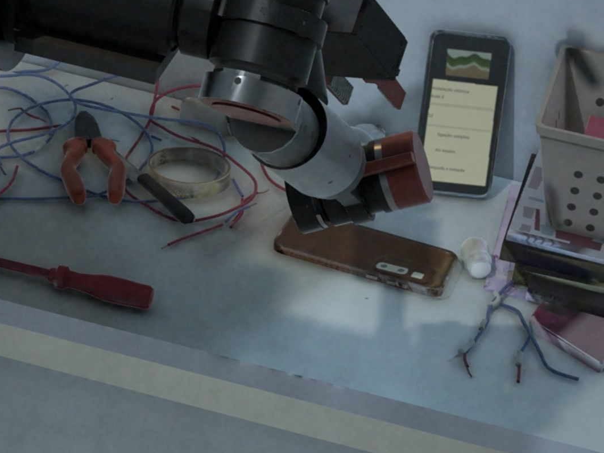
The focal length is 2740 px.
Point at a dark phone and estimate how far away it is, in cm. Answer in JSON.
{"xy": [464, 101], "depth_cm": 275.3}
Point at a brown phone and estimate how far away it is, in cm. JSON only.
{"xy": [409, 263], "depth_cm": 263.0}
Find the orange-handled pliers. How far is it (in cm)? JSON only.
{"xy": [90, 129], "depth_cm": 277.1}
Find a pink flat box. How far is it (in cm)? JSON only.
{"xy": [573, 323], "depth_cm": 257.5}
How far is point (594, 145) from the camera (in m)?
2.570
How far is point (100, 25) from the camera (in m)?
1.992
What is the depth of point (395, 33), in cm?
255.7
